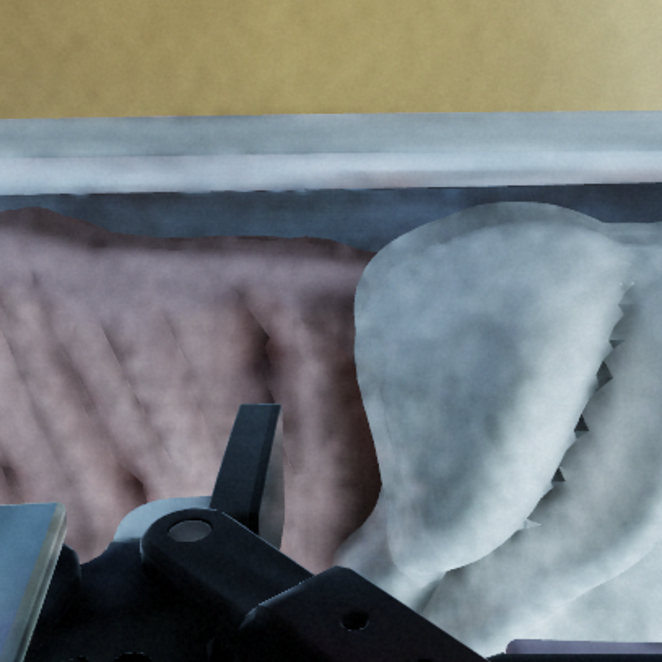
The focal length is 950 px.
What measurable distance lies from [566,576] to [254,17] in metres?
0.18

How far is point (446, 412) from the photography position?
147 mm

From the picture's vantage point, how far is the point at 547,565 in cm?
16.2

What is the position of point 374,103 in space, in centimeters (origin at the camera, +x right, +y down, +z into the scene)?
(1.3, -6.6, 27.4)

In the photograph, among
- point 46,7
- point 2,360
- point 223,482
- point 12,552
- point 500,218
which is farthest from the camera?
point 46,7

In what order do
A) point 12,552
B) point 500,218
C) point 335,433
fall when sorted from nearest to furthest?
point 12,552, point 500,218, point 335,433

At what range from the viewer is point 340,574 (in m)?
0.10

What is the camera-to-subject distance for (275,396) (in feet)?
0.69

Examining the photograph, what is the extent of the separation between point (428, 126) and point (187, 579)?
61 mm

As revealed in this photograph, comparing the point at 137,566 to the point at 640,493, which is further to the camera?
the point at 640,493

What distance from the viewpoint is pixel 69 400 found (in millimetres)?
223

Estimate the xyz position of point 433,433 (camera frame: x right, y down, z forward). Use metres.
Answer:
(0.016, 0.016, 0.150)

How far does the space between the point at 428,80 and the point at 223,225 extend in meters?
0.07

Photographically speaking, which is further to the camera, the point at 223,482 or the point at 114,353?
the point at 114,353

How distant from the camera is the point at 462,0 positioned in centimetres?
26.8

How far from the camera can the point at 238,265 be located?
0.22 meters

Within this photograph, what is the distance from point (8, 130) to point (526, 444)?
84 millimetres

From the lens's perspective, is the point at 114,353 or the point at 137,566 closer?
the point at 137,566

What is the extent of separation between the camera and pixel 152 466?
0.21m

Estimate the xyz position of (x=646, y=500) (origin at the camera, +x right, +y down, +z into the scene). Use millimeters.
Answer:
(47, 25, 142)

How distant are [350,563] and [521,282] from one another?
0.08 metres

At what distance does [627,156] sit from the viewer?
12.7cm

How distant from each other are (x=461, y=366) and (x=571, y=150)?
0.04m
